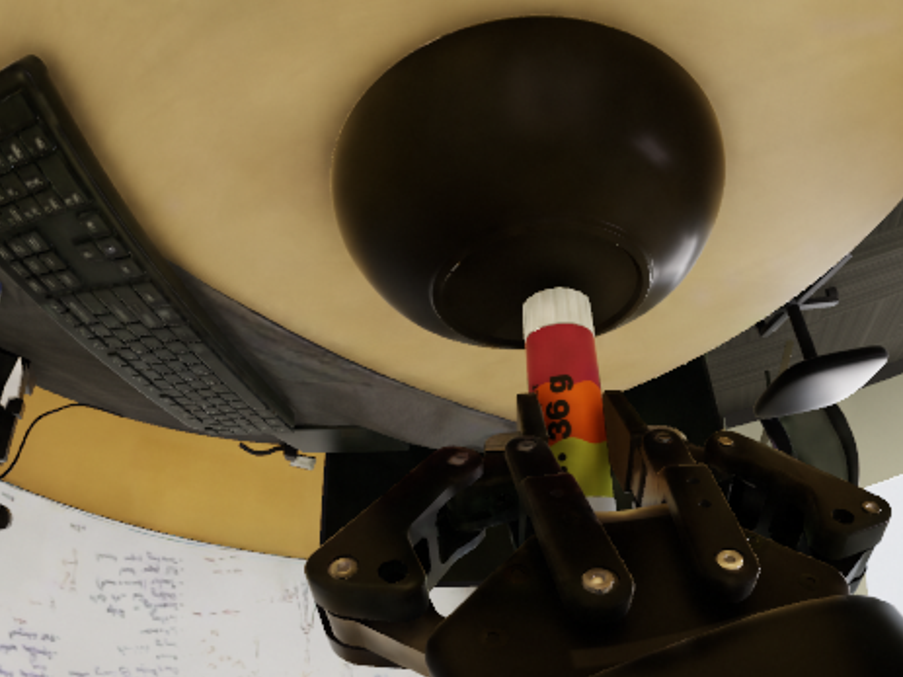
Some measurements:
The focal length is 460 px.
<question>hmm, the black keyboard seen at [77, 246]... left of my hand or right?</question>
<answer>left</answer>
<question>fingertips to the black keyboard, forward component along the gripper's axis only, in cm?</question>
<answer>4.4</answer>
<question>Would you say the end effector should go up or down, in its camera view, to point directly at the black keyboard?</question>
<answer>up</answer>
